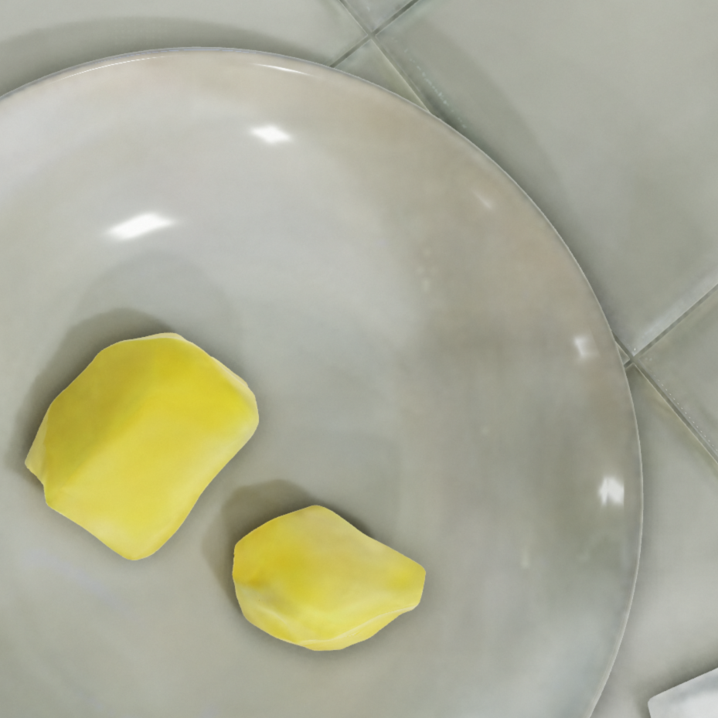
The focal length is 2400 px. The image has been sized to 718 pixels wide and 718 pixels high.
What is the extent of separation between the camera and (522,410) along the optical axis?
24.26 inches

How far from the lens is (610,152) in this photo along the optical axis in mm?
646

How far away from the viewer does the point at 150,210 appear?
60.6 cm

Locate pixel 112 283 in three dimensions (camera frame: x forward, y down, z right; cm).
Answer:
(60.6, -1.9, -6.2)

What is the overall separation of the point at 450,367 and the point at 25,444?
110 mm

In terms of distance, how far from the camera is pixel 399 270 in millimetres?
617

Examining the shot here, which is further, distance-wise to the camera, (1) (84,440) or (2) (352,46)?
(2) (352,46)

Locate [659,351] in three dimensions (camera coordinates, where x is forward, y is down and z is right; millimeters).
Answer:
(643, -2, 81)

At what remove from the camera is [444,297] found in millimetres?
618

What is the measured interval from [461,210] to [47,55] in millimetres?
115

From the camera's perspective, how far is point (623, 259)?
0.643 m

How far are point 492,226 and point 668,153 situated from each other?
67 mm

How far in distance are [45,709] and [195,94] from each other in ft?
0.514

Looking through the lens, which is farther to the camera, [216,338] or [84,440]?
[216,338]

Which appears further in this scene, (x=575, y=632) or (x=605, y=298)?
(x=605, y=298)

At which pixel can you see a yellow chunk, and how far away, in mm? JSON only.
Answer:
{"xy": [324, 590], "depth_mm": 577}

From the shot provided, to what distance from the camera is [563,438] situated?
2.010 feet

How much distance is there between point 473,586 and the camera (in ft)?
2.013
